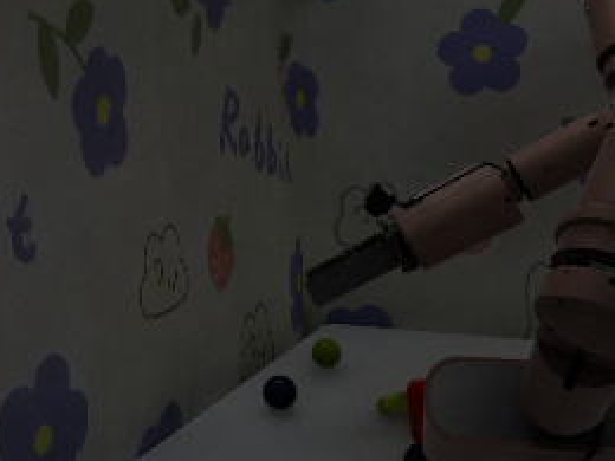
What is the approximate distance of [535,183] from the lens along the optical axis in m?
0.994

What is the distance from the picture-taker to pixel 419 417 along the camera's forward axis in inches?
34.06

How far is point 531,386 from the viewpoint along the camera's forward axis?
603 mm

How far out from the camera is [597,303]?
50.2 cm

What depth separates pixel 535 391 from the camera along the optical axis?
59.8 centimetres

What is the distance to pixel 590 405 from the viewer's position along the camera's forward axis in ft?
1.900

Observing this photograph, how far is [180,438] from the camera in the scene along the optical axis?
0.972m

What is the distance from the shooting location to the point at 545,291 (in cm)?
52.2

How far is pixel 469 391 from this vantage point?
26.07 inches
